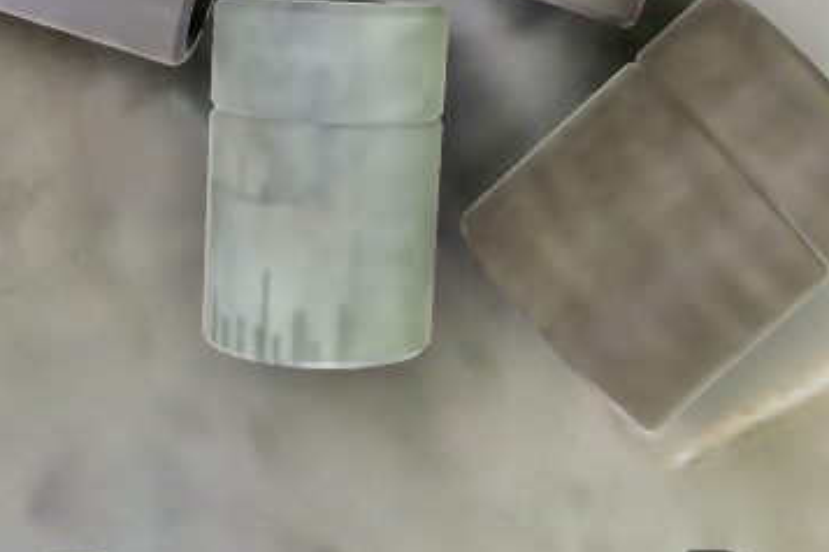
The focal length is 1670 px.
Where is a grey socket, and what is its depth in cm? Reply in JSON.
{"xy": [307, 286], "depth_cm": 17.3}
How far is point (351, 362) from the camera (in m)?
0.175
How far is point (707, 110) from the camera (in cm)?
16.6
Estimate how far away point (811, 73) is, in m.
0.164
